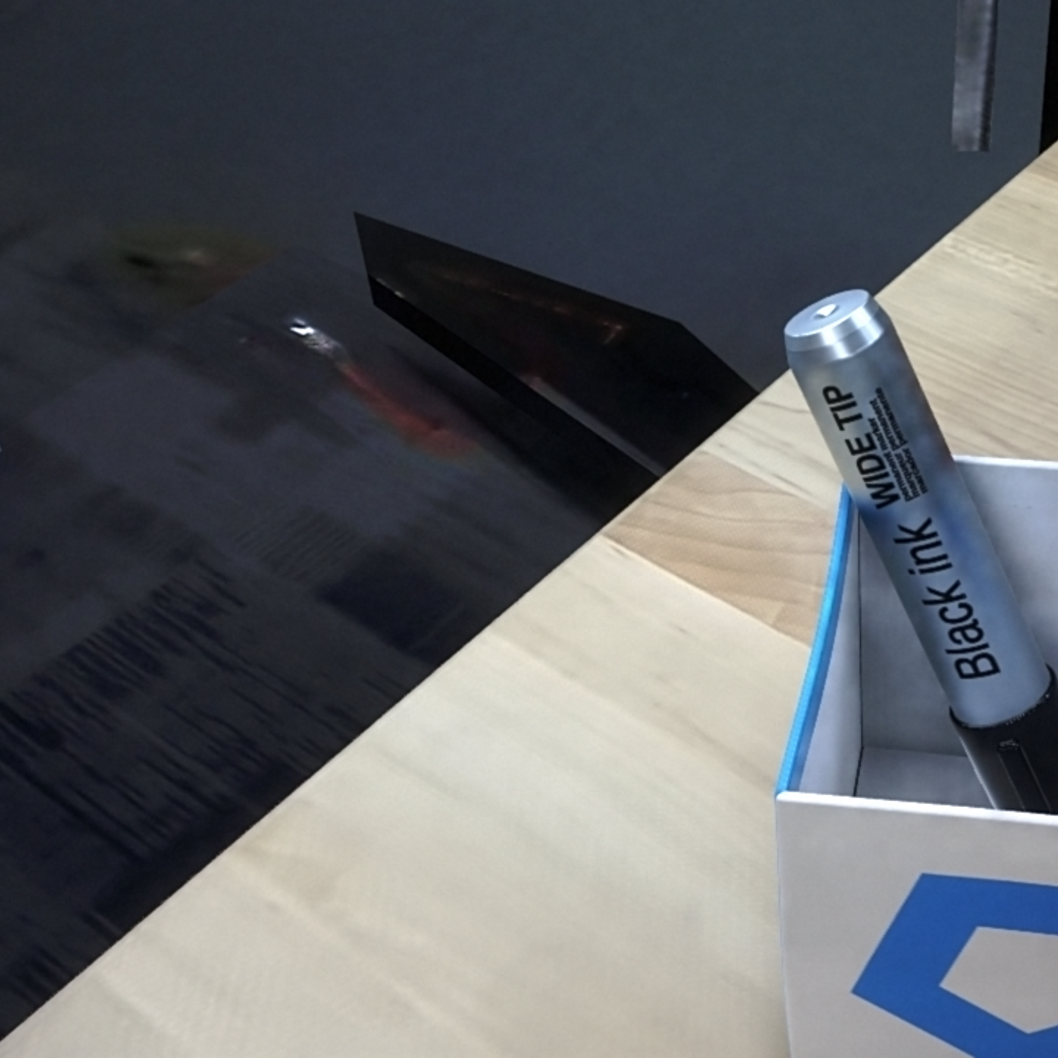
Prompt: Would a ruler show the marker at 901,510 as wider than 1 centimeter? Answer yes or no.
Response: Yes

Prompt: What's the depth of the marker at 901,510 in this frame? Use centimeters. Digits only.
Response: 35

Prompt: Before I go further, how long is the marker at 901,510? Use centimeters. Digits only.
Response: 9

